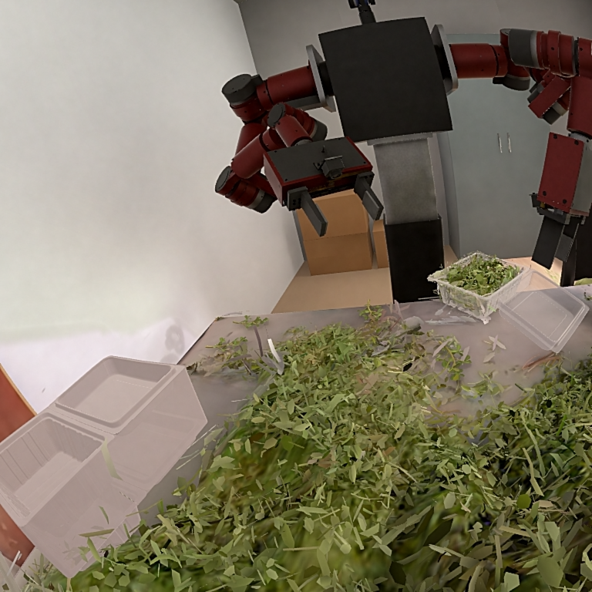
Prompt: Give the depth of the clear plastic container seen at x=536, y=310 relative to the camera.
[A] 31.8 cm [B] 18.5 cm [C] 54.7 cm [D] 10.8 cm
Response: [A]

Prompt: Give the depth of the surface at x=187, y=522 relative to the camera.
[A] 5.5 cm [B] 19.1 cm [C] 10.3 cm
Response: [B]

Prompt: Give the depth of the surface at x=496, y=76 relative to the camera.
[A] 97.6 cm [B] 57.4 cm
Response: [B]

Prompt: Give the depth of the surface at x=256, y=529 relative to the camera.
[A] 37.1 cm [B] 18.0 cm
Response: [B]

